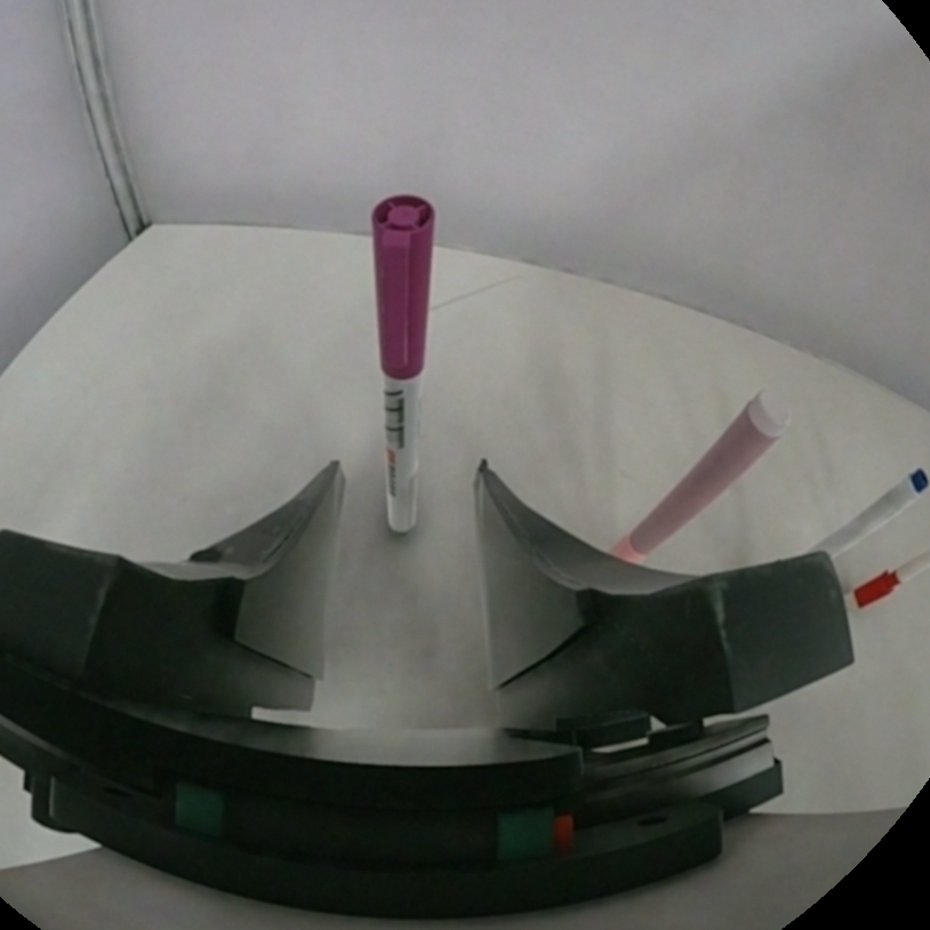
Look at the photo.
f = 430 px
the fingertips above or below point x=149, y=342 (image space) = Below
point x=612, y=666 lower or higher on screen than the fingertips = Lower
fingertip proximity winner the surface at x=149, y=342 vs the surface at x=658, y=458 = The surface at x=658, y=458
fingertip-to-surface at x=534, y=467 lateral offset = 6.0 cm to the right
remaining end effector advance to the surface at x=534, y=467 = 3.3 cm
